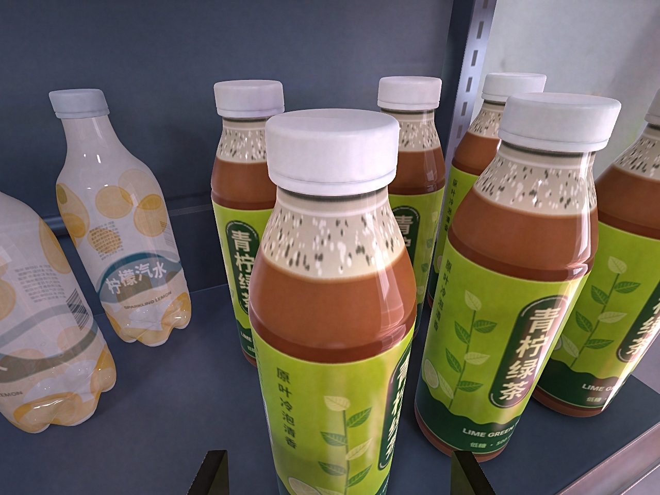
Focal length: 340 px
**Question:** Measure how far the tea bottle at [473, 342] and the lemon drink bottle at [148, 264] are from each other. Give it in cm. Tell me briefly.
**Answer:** Just about 23.2 centimeters.

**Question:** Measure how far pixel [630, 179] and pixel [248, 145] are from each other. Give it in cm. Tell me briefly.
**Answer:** Just about 20.3 centimeters.

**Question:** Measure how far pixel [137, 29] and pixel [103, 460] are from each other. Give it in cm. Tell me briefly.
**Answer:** Just about 30.6 centimeters.

